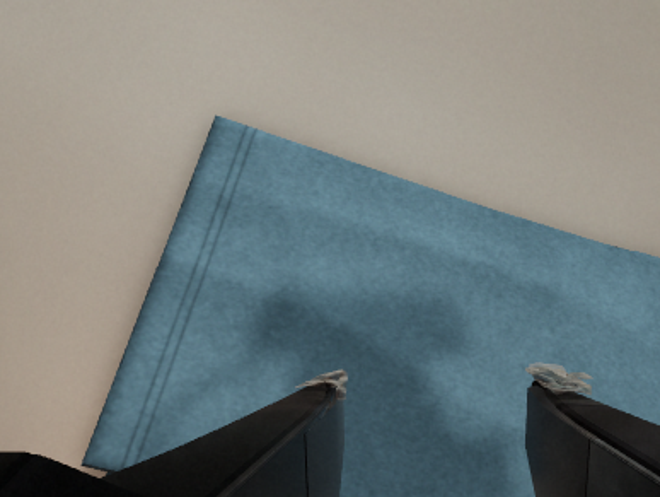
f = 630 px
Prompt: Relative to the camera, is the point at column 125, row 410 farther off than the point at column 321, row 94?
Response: No.

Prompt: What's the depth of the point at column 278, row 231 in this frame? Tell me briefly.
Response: Its depth is about 282 mm.

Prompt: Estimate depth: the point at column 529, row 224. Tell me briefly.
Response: Its depth is about 304 mm.

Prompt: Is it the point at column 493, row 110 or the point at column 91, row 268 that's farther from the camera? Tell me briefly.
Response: The point at column 493, row 110, it's more distant.

